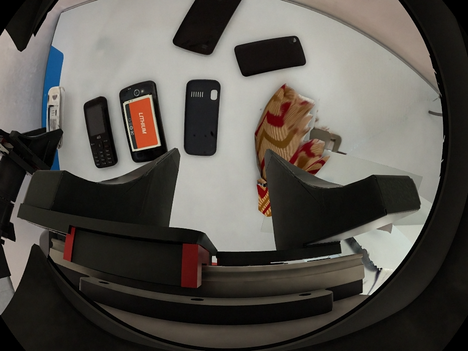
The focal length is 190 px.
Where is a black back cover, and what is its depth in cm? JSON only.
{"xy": [200, 125], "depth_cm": 28.2}
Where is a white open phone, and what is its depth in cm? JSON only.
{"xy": [57, 94], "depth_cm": 20.9}
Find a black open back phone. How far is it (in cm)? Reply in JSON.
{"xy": [148, 86], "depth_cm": 24.9}
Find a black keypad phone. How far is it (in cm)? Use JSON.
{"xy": [102, 145], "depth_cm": 27.3}
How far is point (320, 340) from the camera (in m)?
0.011
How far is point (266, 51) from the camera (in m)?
0.239
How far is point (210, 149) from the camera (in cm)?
29.5
